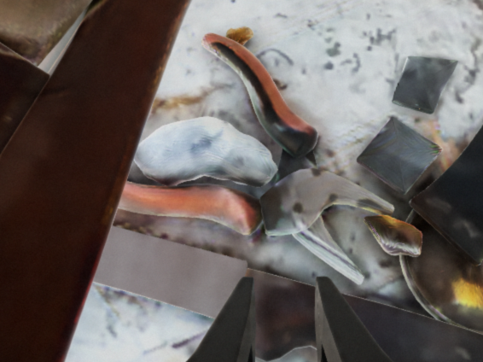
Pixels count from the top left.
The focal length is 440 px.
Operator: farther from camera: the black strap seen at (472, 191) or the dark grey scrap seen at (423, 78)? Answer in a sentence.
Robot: Checking the black strap seen at (472, 191) against the dark grey scrap seen at (423, 78), the farther from the camera turns out to be the dark grey scrap.
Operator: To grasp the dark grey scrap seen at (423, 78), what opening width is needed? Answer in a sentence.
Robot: The dark grey scrap seen at (423, 78) is roughly 1.0 inches across.
